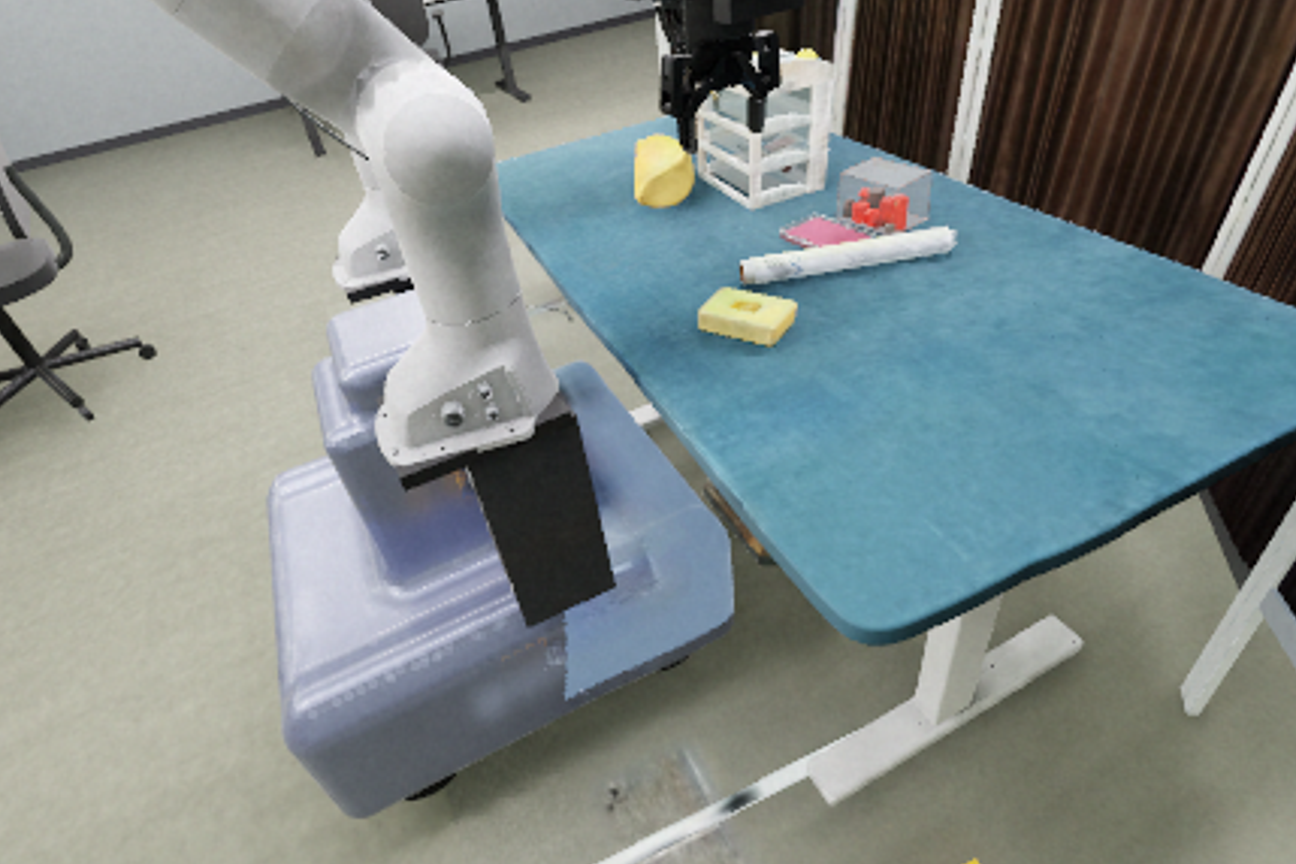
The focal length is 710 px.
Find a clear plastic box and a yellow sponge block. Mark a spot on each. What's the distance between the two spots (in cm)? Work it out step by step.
Clear plastic box: pixel (907, 191), depth: about 105.8 cm
Yellow sponge block: pixel (771, 315), depth: about 89.9 cm
Offset in the image plane: about 31.0 cm
Depth offset = 105.8 - 89.9 = 15.9 cm
Total distance = sqrt(offset in the image plane^2 + depth offset^2) = sqrt(31.0^2 + 15.9^2) = 34.8 cm
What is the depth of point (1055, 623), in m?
1.303
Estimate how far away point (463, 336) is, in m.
0.755
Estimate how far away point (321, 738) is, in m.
0.967
